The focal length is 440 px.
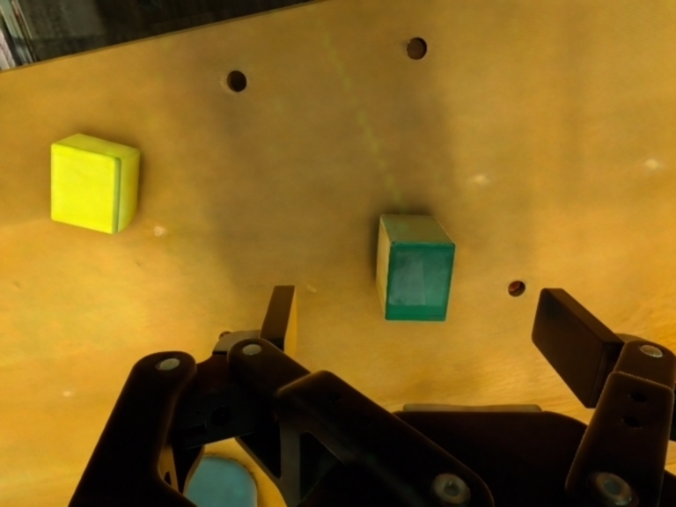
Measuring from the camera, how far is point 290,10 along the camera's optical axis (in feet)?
0.617

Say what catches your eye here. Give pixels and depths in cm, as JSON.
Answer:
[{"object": "green box", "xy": [421, 242], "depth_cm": 18.3}, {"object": "yellow box", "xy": [87, 186], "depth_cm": 18.4}]

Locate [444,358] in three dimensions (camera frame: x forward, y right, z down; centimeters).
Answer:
(25.1, 6.1, 6.0)

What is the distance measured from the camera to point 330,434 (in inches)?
3.10

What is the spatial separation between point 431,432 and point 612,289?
199mm

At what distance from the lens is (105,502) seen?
0.068 metres

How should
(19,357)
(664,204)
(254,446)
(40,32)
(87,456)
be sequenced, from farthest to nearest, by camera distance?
(40,32) > (87,456) > (19,357) > (664,204) > (254,446)

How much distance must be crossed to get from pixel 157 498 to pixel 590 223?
8.90 inches

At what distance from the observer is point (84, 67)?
0.640 feet

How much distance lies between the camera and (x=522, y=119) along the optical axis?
20.5 cm

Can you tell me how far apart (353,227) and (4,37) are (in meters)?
0.908

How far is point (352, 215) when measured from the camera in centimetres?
22.0

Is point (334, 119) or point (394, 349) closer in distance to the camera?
point (334, 119)

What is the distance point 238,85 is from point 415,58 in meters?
0.083

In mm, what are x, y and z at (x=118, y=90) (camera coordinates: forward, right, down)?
(198, -99, -74)

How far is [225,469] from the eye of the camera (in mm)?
263

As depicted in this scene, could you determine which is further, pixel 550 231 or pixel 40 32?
pixel 40 32

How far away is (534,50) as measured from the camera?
19.5 centimetres
